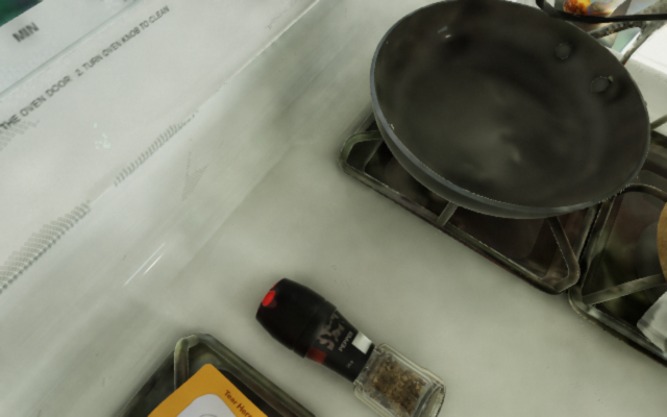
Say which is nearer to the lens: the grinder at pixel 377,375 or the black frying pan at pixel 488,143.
the grinder
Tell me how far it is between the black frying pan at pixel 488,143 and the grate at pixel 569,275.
0.115 m or so.
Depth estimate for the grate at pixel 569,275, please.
The depth is 0.270 m.
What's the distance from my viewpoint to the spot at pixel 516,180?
0.288 m.
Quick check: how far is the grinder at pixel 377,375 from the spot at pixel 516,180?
The distance is about 0.179 m.
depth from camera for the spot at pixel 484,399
I'd say 0.256 m.
